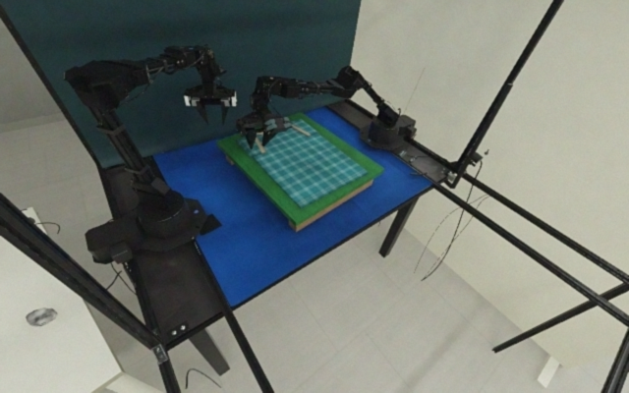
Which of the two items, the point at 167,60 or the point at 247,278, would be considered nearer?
the point at 167,60

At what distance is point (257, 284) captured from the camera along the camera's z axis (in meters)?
0.718

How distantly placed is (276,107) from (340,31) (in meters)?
0.454

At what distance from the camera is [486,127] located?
0.907 meters

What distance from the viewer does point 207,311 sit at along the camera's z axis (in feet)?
2.163

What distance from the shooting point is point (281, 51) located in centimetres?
111.3

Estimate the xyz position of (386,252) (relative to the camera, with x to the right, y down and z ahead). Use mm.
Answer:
(438, 337, 1606)

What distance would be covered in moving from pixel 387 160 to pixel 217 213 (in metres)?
0.727

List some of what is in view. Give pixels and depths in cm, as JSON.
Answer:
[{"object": "board", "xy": [273, 194], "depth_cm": 83.8}]

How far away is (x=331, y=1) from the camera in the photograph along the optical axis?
1106 mm

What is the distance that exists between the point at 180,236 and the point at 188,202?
0.132 metres

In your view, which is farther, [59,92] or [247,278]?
[59,92]

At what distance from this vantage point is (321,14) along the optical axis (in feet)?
3.658

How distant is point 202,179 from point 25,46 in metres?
0.556

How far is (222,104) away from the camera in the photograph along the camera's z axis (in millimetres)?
839

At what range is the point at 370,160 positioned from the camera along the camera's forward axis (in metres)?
1.001

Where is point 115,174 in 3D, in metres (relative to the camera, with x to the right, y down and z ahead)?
(-0.724, -0.080, 0.963)
